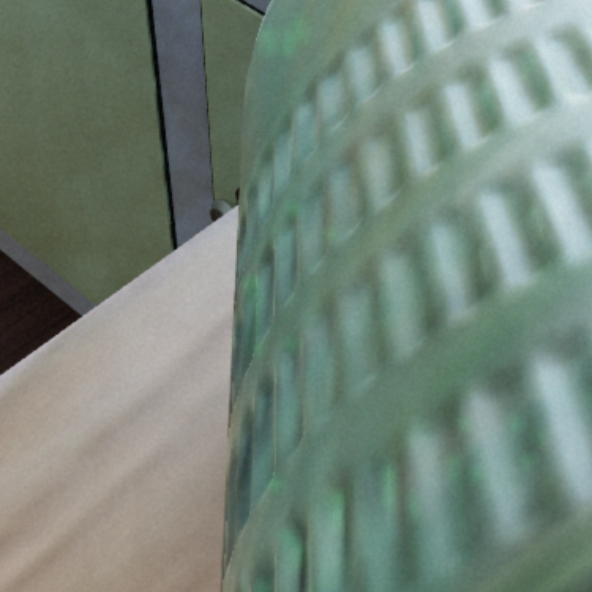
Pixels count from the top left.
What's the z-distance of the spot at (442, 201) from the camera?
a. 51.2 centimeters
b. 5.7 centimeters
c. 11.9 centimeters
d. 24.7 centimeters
c

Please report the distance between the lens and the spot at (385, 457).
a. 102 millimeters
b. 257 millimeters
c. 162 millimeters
a

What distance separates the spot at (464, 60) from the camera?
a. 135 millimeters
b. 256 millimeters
a

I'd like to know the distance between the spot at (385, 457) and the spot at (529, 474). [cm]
1.6 centimeters

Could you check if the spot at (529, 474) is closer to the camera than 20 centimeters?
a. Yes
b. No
a

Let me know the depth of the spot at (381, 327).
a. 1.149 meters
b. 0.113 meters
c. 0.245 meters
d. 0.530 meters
b

